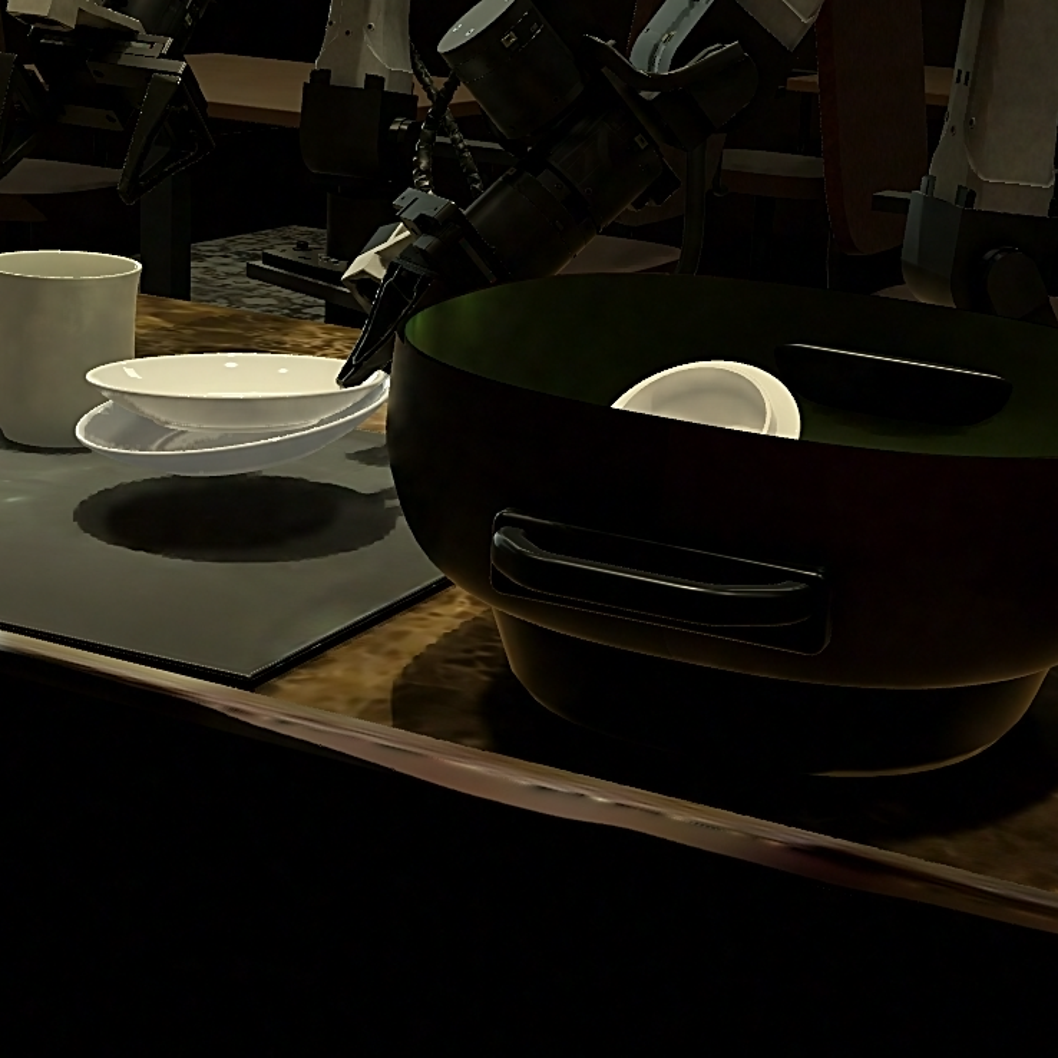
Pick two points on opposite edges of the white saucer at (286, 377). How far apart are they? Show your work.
True size ≈ 12.8 cm
Edge pixels: (101, 392), (368, 392)
Apparent size = 368 − 101 = 267 px
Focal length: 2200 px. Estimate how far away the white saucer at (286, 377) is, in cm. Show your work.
Depth = focal length × true size / apparent size = 2200 × 12.8 / 267 = 105.5 cm
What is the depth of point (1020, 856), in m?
0.79
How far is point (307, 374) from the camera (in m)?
1.16
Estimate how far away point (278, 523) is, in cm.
110.8
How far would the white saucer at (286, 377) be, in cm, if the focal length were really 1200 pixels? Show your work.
Depth = focal length × true size / apparent size = 1200 × 12.8 / 267 = 57.5 cm
